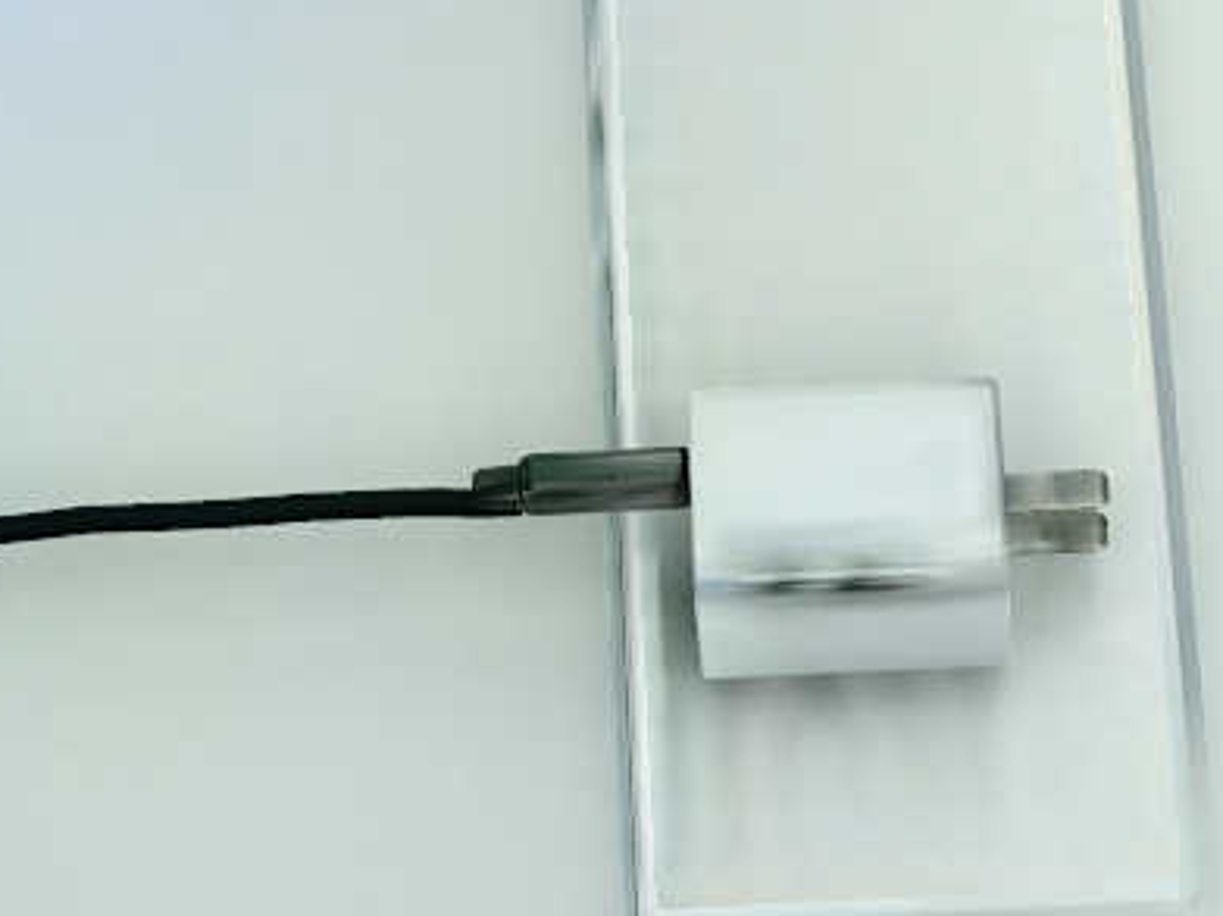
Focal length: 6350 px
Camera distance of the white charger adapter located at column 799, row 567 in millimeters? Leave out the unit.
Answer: 924
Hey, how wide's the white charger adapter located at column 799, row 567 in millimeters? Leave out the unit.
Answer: 43
